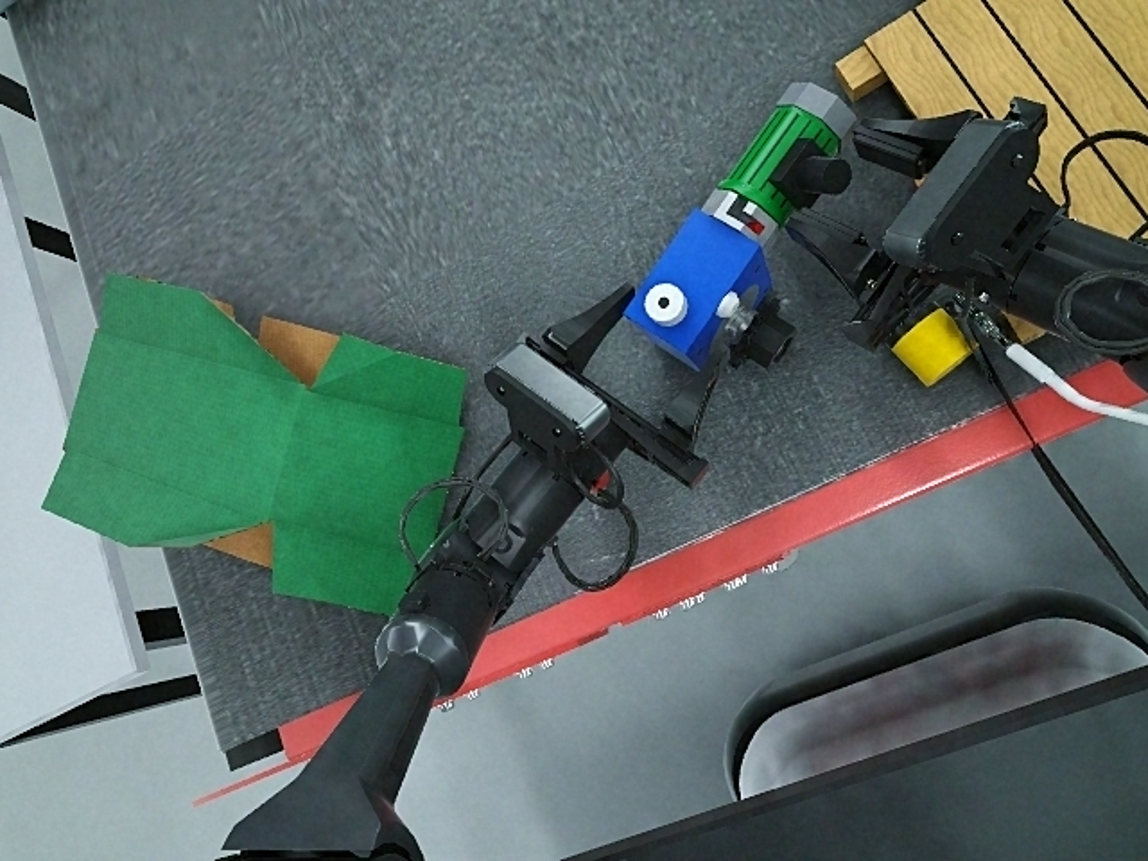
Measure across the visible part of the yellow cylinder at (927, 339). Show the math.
Physical span ≈ 4.5 cm
Opposite edges: (907, 320), (955, 367)
Span in the image = √((955 - 907)² + (367 - 320)²) = 67 px
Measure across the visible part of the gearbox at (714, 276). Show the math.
Physical span ≈ 11.4 cm
Opposite edges: (665, 349), (760, 210)
Span in the image = √((760 - 665)² + (349 - 210)²) = 168 px
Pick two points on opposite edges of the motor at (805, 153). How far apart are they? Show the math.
Physical span ≈ 10.1 cm
Opposite edges: (751, 229), (842, 102)
Span in the image = √((842 - 751)² + (229 - 102)²) = 156 px
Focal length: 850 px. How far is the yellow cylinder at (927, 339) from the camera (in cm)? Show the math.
Distance from the camera = focal length · physical span / span in the image = 850 · 4.5 / 67 = 57.1 cm
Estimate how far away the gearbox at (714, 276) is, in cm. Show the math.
Distance from the camera = focal length · physical span / span in the image = 850 · 11.4 / 168 = 57.7 cm
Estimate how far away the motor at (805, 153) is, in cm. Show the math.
Distance from the camera = focal length · physical span / span in the image = 850 · 10.1 / 156 = 55.0 cm
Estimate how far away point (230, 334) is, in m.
0.715
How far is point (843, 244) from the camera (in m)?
0.511
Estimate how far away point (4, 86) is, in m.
1.756
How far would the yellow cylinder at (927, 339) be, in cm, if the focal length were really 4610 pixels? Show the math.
Distance from the camera = focal length · physical span / span in the image = 4610 · 4.5 / 67 = 309.6 cm
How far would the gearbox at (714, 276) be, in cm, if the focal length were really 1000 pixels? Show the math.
Distance from the camera = focal length · physical span / span in the image = 1000 · 11.4 / 168 = 67.9 cm
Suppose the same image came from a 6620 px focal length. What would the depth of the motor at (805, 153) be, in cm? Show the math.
Distance from the camera = focal length · physical span / span in the image = 6620 · 10.1 / 156 = 428.6 cm
